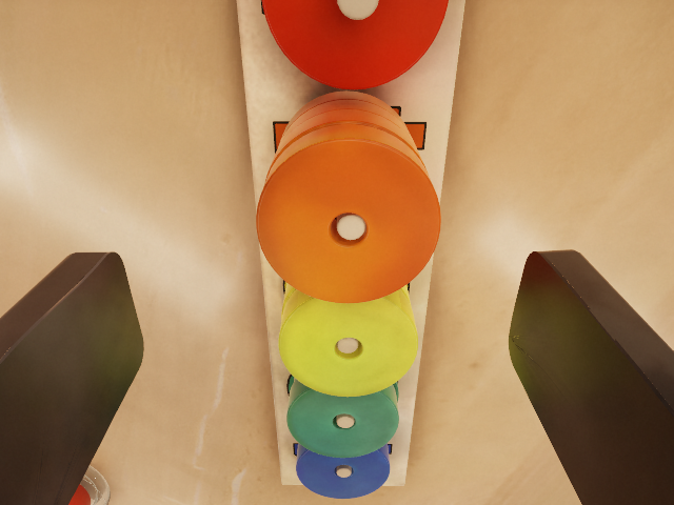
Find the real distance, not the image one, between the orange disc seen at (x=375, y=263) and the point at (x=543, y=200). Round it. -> approx. 8cm
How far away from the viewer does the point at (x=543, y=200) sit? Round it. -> approx. 15cm
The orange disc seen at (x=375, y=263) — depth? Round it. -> approx. 10cm
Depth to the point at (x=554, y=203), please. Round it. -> approx. 15cm
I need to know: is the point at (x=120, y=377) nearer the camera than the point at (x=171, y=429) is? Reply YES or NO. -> YES
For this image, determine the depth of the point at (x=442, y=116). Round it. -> approx. 12cm
